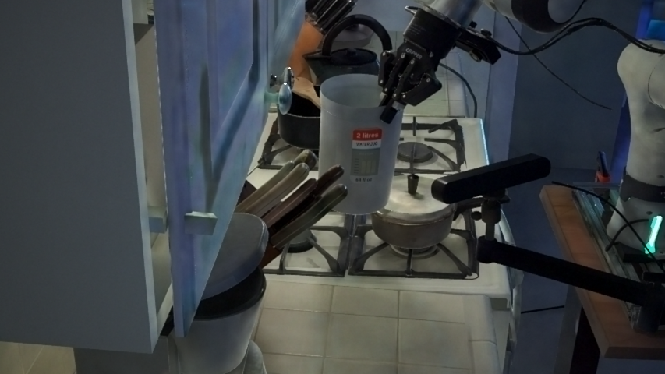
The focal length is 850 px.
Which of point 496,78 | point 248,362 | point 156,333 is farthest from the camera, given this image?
point 496,78

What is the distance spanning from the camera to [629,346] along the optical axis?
150.7cm

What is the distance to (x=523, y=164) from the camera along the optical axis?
1.160 meters

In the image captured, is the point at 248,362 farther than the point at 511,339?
No

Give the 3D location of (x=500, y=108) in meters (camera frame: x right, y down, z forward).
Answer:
(0.572, -0.268, 2.906)

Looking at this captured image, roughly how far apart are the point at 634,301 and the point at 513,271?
0.489 meters

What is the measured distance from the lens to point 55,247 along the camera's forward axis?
542 mm

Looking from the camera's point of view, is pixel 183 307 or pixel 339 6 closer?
pixel 183 307

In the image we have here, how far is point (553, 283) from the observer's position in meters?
3.119

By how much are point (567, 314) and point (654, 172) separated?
40.5 centimetres

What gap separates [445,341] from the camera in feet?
4.357

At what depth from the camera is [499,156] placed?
2.992 metres

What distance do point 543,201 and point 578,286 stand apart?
0.879 m

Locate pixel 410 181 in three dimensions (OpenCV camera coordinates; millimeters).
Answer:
(141, -9, 1535)

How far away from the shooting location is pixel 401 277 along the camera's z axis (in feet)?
4.888

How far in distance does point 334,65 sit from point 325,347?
101.5 cm

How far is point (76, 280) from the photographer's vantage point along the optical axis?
1.814 ft
